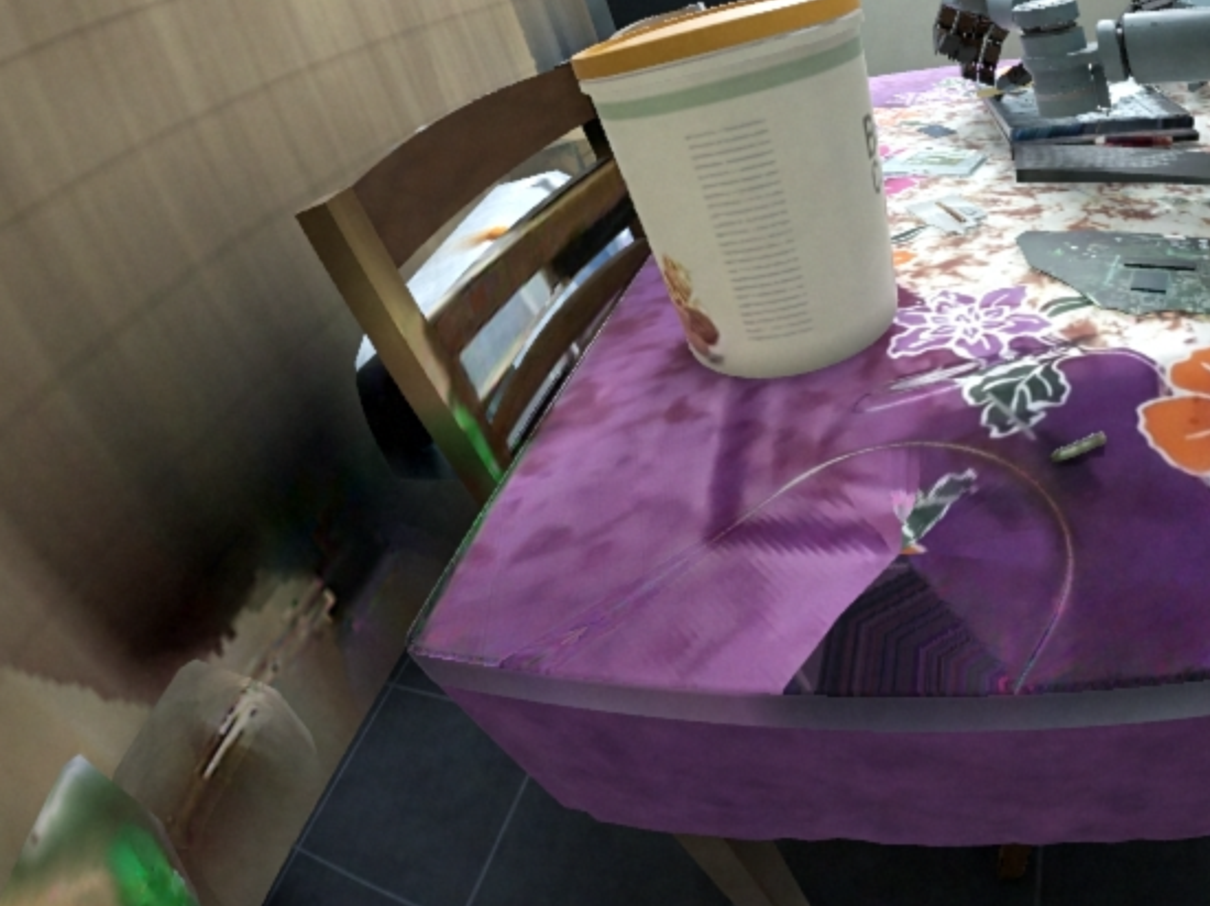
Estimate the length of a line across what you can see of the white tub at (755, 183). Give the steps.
Actual size ≈ 15.0 cm
Edge pixels: (640, 219), (879, 160)
Size in pixels = √((879 - 640)² + (219 - 160)²) = 246 px
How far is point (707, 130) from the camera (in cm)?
35.7
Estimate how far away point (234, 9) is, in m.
1.06
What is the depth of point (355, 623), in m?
1.32
